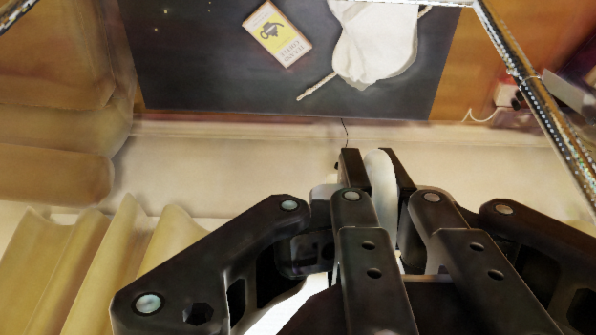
Q1. Guess how far the yellow rectangular block seen at (276, 32) is from the lens.
A1. 1.16 m.

Q2. Quick one: depth of the spot at (541, 72)?
A2. 1.75 m.

Q3. Depth comparison between the spot at (16, 250) and the spot at (442, 140): which is farther?
A3. The spot at (442, 140).

